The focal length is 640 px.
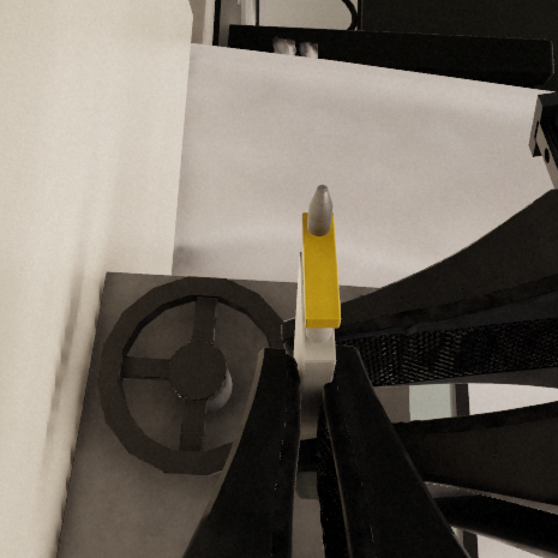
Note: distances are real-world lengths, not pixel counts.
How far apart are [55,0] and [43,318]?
118 millimetres

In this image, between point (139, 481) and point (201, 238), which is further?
point (201, 238)

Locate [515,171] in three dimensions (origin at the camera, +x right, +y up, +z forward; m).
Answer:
(0.192, 0.088, 0.516)

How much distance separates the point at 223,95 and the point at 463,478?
1.477 ft

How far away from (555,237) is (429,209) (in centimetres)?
38.9

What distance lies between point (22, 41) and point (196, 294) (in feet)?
0.391

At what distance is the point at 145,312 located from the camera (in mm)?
270

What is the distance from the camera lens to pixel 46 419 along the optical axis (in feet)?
0.830

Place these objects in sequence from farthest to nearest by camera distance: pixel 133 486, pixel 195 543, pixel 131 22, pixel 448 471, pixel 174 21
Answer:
pixel 174 21, pixel 131 22, pixel 133 486, pixel 448 471, pixel 195 543

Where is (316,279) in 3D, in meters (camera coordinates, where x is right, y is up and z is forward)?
(0.005, 0.000, 0.094)

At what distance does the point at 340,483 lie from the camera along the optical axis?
0.090 m

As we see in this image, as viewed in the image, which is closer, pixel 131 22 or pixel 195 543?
pixel 195 543

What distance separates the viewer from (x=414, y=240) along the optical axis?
508mm

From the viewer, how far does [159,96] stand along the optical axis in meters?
0.413

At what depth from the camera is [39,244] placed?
0.760 feet

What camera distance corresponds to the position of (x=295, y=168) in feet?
1.691

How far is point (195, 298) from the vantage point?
0.277m

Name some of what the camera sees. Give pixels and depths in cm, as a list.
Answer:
- flat rectangular block [322,280]: 9.4 cm
